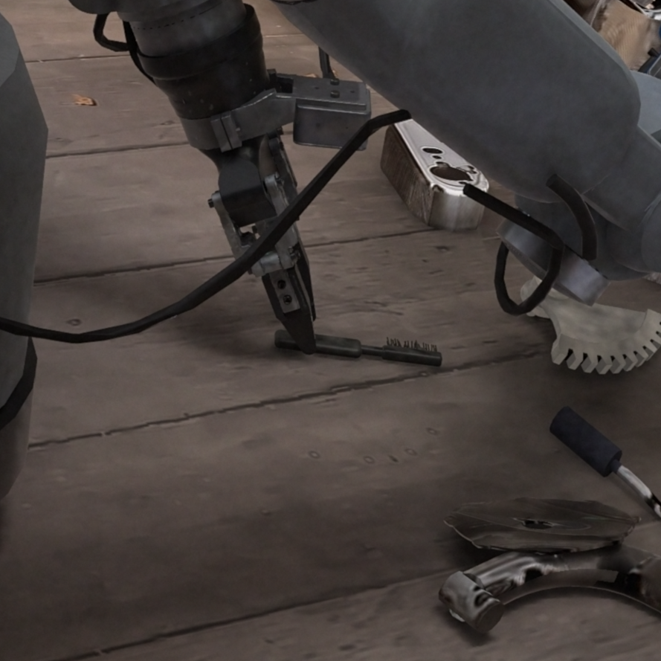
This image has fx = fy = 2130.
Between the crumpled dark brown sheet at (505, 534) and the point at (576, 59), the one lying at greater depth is the crumpled dark brown sheet at (505, 534).
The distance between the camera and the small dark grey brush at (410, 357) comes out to 1.255 m.
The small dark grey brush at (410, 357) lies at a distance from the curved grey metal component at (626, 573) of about 0.249 m.
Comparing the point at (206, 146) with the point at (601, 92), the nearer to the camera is the point at (601, 92).
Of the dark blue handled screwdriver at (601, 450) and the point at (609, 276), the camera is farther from the dark blue handled screwdriver at (601, 450).
